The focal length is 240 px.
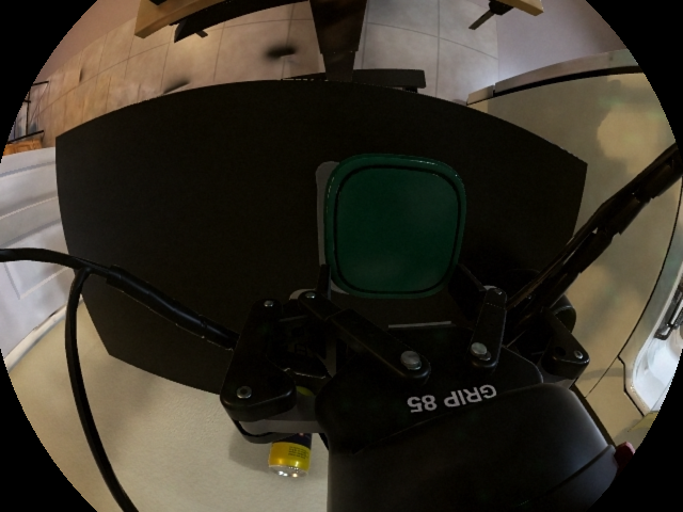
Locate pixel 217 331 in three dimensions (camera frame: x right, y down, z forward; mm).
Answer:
(-56, 34, 96)

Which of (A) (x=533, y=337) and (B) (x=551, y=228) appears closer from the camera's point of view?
(A) (x=533, y=337)

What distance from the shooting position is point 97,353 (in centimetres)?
35.5

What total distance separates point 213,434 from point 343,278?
39.4cm

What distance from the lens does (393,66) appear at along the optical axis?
751 millimetres

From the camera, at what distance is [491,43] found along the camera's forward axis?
2.160ft

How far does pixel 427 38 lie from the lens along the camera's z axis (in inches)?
27.04

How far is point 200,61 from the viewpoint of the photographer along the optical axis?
0.703 meters

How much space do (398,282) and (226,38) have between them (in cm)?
121.1

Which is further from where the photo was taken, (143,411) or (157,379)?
(157,379)

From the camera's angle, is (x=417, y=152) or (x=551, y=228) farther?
(x=551, y=228)

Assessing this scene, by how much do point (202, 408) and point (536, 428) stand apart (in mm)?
504

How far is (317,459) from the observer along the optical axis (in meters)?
0.296

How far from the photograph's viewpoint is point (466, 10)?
0.595 meters

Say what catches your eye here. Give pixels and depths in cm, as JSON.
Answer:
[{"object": "green lid", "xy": [418, 204], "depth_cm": 13.2}]

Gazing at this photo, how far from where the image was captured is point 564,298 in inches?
7.21

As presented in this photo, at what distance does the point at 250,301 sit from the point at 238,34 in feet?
3.676

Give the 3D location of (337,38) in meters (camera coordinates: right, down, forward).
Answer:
(-0.008, -0.442, 0.358)
